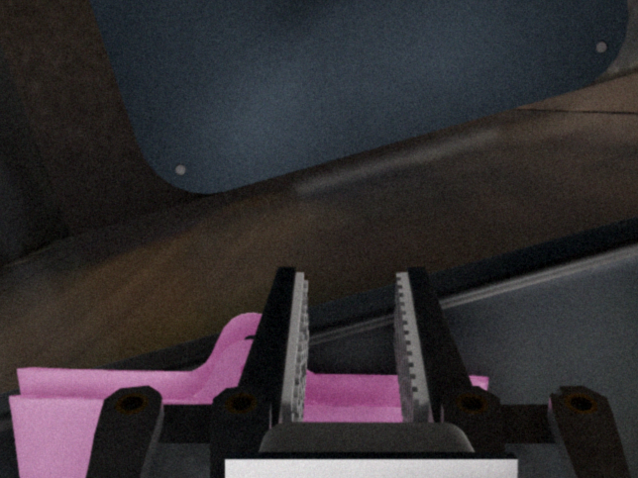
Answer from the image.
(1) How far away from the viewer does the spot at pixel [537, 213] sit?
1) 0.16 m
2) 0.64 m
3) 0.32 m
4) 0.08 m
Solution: 3) 0.32 m
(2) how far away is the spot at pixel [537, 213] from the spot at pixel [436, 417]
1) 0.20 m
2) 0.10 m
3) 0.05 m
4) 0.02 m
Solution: 1) 0.20 m
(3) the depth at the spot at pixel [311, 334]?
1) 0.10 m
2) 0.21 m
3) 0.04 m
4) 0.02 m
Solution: 2) 0.21 m
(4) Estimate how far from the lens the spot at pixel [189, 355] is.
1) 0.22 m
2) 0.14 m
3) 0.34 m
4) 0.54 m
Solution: 1) 0.22 m
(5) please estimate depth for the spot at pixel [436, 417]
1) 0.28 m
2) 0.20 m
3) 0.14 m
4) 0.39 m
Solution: 3) 0.14 m
